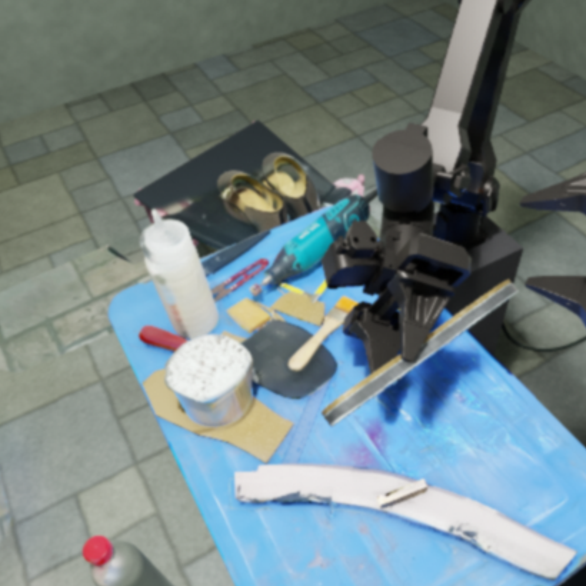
How far back from the lens is the black rounded sheet located at <323, 365>? Tell me briefly.
Looks like 74.5 cm.
How far off is the spot at <260, 349> from whoever took this picture? Answer in a sentence.
It's about 77.1 cm away.
So how far away from us is the long curved whitish-pink strip located at <495, 530> in this picture? Answer in a sentence.
I'd say 55.7 cm.
Which of the spot at <335, 200> and the spot at <555, 532> is the camera farther from? Answer in a sentence.
My answer is the spot at <335, 200>.
